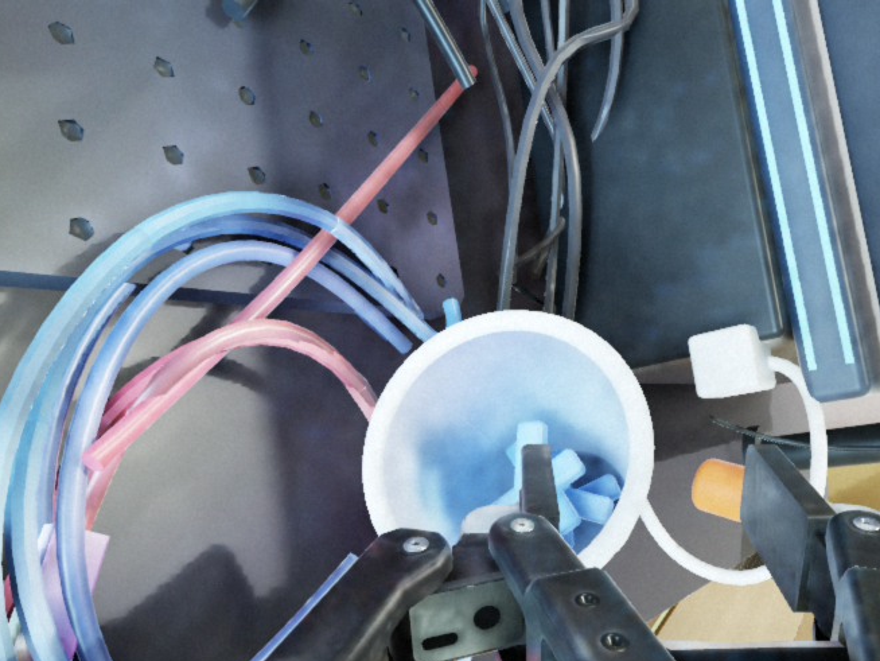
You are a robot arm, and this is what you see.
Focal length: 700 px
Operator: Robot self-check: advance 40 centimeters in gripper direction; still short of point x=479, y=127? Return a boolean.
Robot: false
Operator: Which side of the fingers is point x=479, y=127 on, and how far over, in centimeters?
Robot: left: 5.0 centimeters
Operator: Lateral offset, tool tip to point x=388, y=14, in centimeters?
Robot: left: 8.3 centimeters
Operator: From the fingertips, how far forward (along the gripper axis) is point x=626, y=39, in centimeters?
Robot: around 20.1 centimeters
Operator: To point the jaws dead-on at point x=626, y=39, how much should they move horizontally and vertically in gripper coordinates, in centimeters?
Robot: right: 1.8 centimeters, then up: 12.6 centimeters
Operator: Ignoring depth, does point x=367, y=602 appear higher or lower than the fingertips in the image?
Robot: lower
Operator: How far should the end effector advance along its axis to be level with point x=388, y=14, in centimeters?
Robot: around 14.9 centimeters
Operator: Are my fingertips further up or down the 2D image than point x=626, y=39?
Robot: down
